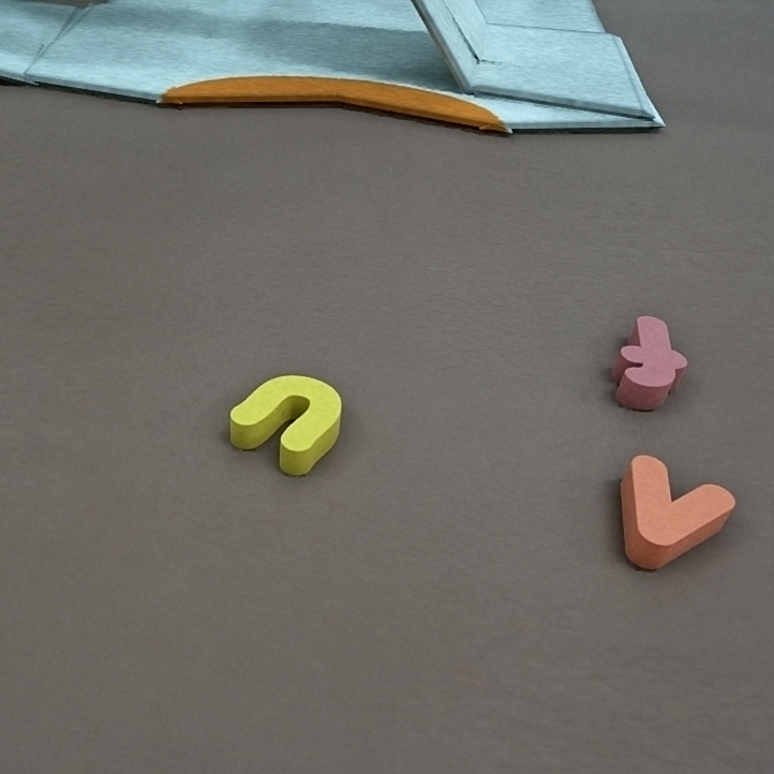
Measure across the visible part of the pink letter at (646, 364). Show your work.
Actual span ≈ 1.7 cm
Edges: (620, 351), (679, 381)
Span in pixels = √((679 - 620)² + (381 - 351)²) = 66 px
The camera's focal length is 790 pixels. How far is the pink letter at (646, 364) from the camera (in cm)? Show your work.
Depth = focal length × actual span / span in pixels = 790 × 1.7 / 66 = 20.3 cm
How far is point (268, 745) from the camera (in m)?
0.134
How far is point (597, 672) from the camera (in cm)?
14.7
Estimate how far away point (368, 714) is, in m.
0.139
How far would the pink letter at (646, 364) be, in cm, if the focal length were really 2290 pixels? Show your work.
Depth = focal length × actual span / span in pixels = 2290 × 1.7 / 66 = 59.0 cm
